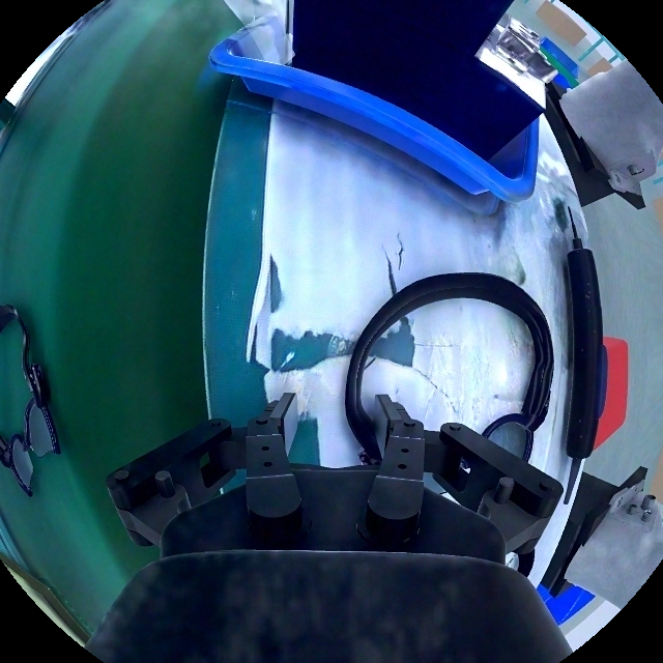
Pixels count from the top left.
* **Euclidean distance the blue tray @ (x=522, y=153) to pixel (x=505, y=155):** 21 millimetres
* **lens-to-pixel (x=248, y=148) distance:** 156 millimetres
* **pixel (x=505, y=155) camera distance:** 151 millimetres
